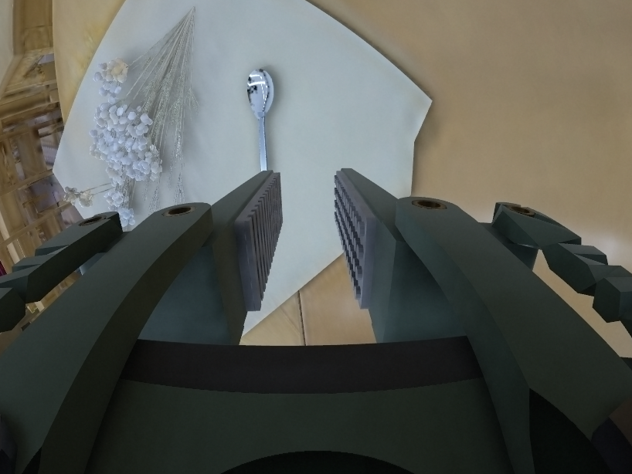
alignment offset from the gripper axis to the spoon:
left: 0.037 m and up: 0.064 m
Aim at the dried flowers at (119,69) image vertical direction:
up
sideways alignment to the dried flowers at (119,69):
left: 0.208 m
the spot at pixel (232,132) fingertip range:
0.181 m
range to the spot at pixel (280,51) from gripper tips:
0.169 m
